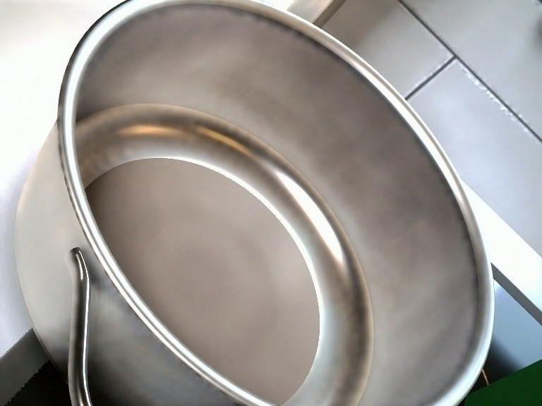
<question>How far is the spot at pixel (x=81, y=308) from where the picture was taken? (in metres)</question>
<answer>0.148</answer>
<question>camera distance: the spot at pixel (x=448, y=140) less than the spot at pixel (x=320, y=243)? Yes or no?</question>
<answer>No.</answer>
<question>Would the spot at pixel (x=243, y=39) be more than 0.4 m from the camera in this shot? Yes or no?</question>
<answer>No.</answer>
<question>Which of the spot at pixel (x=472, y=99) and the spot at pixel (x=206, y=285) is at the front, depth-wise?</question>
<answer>spot at pixel (x=206, y=285)</answer>
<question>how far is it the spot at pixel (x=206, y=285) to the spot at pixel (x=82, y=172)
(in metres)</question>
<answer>0.047</answer>
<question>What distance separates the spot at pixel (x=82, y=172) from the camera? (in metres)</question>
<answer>0.217</answer>
